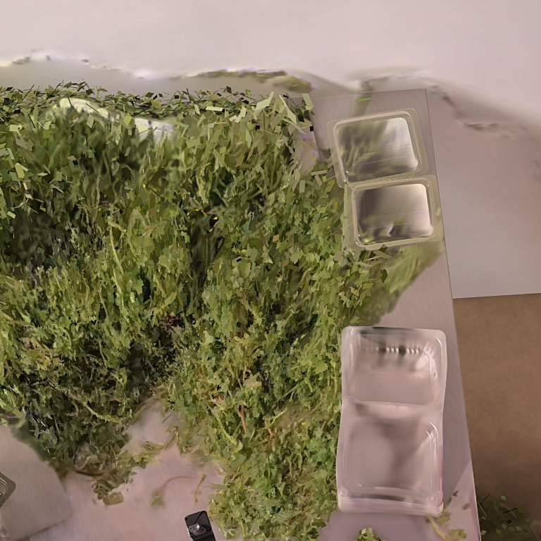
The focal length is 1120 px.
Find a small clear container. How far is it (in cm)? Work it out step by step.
Position in the image: (375, 153)
Edge pixels: (331, 156), (422, 139)
Size in pixels = √((422 - 331)² + (156 - 139)²) = 93 px
True size ≈ 14.0 cm
Distance from the camera = focal length × true size / size in pixels = 1120 × 14.0 / 93 = 168.6 cm
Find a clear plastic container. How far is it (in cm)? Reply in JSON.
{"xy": [397, 213], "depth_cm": 161.9}
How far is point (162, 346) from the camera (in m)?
1.570
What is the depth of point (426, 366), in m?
1.504
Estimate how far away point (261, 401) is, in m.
1.531
